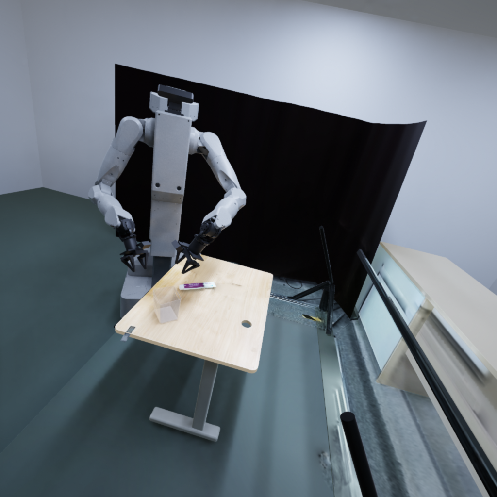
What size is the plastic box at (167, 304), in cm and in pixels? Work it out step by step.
Physical span ≈ 15.1 cm
Edges: (164, 287), (170, 321)
Apparent span = √((170 - 164)² + (321 - 287)²) = 35 px
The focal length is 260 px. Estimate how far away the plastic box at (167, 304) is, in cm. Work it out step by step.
Distance from the camera = focal length · physical span / apparent span = 260 · 15.1 / 35 = 112.2 cm
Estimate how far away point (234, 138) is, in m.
2.454
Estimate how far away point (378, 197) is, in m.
2.173
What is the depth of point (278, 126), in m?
2.348
